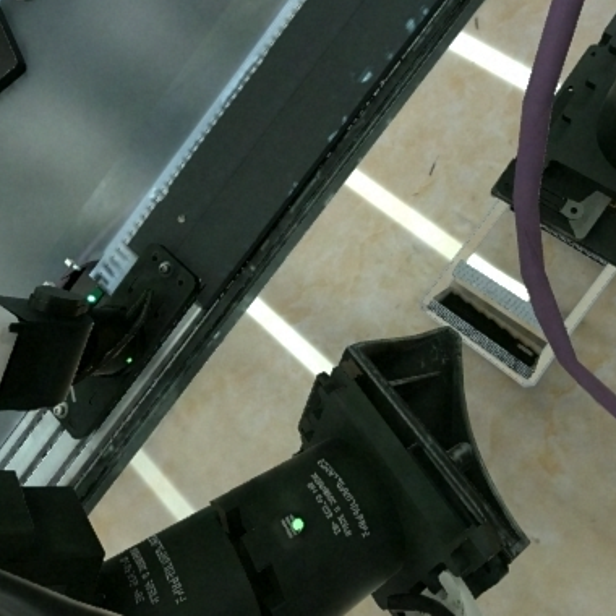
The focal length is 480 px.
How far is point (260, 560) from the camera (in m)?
0.151
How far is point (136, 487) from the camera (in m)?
0.462
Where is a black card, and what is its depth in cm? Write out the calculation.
Location: (493, 328)
Edge pixels: (441, 292), (538, 360)
Span in the image = √((538 - 441)² + (360 - 292)²) = 118 px
Physical span ≈ 8.5 cm
Depth = focal length × physical span / span in the image = 480 × 8.5 / 118 = 34.6 cm
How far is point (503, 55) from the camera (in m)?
0.423
